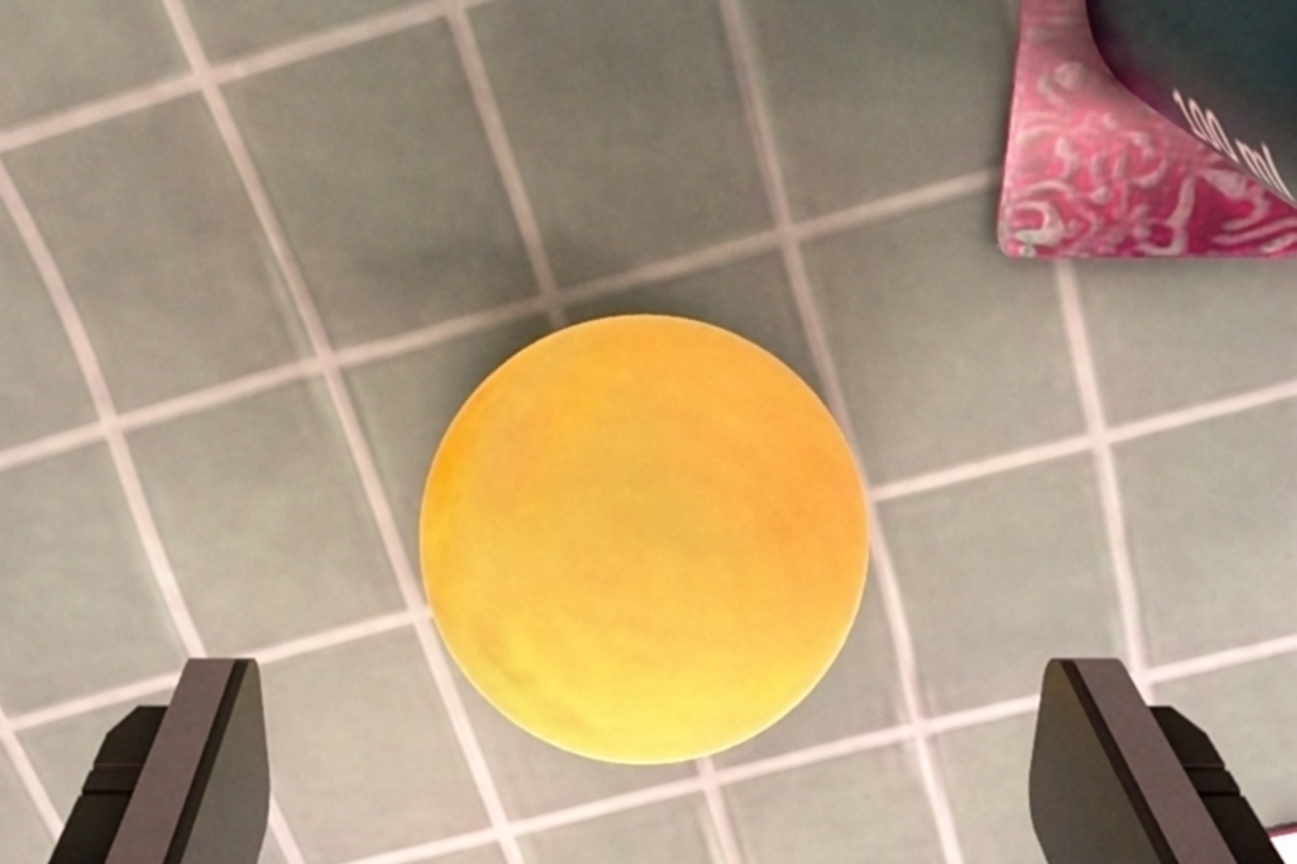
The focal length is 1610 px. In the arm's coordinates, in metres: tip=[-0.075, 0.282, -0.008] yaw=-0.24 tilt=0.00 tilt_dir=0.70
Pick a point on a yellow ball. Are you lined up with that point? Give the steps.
Yellow ball: pixel (597, 591)
Spot straight below the gripper: (643, 626)
Offset right in the image ≈ -0.006 m
Offset up in the image ≈ 0.005 m
Image right, in the arm's axes = (cos(yaw), sin(yaw)) = (cos(-0.24), sin(-0.24)) = (0.971, -0.238)
Image up, in the arm's axes = (-sin(yaw), cos(yaw)) = (0.238, 0.971)
Move = offset right * image right + offset up * image up = -0.006 * (0.971, -0.238) + 0.005 * (0.238, 0.971) = (-0.005, 0.006) m
Goal = tip + move = (-0.075, 0.282) + (-0.005, 0.006) = (-0.080, 0.288) m
Distance to move = sqrt((-0.005)^2 + 0.006^2) = 0.008 m
Lined up (within 0.02 m)? 0.008 < 0.02, so yes
